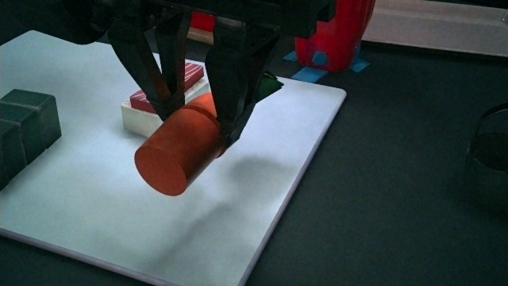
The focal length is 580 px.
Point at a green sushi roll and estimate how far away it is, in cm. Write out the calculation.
Pixel: (47, 112)
Edge pixels: (17, 89), (61, 134)
Size in the image = √((61 - 17)² + (134 - 89)²) = 63 px
True size ≈ 4.8 cm
Distance from the camera = focal length × true size / size in the image = 580 × 4.8 / 63 = 44.2 cm
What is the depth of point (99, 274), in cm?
35.0
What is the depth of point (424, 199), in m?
0.417
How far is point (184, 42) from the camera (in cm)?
36.0
